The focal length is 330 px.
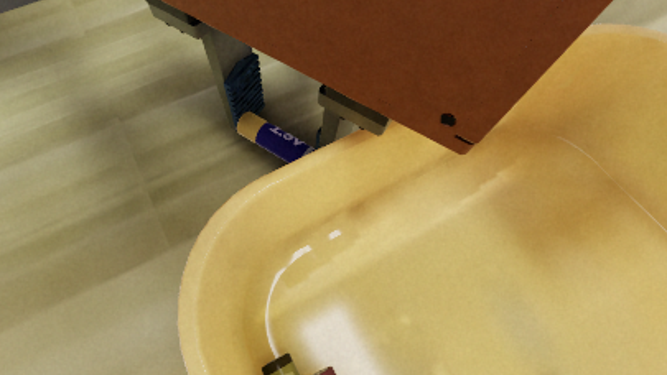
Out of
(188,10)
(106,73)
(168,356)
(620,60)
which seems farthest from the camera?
(106,73)

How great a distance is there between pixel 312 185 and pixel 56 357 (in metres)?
0.146

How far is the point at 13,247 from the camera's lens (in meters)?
0.153

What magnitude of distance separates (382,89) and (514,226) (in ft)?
0.438

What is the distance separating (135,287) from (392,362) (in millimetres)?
131

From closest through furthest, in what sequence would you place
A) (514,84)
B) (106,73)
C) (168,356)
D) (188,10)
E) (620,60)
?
(514,84) → (188,10) → (168,356) → (620,60) → (106,73)

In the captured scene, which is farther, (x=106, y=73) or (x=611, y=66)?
(x=106, y=73)

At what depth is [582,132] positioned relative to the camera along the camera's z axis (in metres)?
0.214

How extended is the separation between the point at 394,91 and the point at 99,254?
6.51 inches

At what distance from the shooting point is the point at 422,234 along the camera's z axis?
183 millimetres

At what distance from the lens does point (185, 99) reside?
20.6 cm

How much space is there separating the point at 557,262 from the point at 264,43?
177 millimetres

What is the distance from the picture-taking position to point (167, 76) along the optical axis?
212 millimetres

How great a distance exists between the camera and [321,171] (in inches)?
5.20

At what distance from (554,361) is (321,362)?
10.6 centimetres

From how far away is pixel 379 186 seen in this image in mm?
178

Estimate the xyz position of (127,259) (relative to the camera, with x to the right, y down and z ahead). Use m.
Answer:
(-0.110, 0.038, 0.159)

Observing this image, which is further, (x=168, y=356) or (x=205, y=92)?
(x=205, y=92)

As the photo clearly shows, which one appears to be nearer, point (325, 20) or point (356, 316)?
point (325, 20)

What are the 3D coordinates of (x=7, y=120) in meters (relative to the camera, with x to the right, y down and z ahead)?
(-0.207, -0.042, 0.184)

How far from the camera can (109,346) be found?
5.53 inches

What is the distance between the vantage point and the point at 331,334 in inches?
6.10

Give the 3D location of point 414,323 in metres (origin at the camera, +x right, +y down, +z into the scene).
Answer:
(0.036, 0.066, 0.162)
